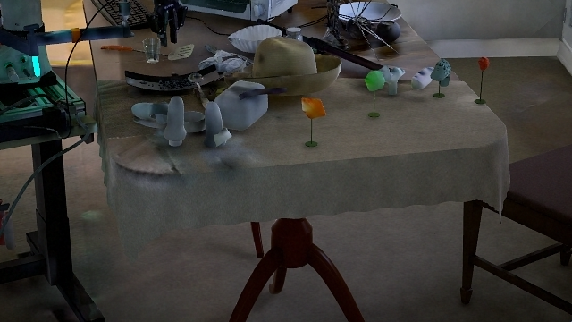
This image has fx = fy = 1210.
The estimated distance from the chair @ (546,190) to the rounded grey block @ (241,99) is 1.01 m.
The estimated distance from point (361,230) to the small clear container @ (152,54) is 1.10 m.
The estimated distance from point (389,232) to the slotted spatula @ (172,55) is 1.09 m.
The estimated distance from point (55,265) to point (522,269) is 1.51 m.
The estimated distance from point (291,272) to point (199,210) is 1.11 m.
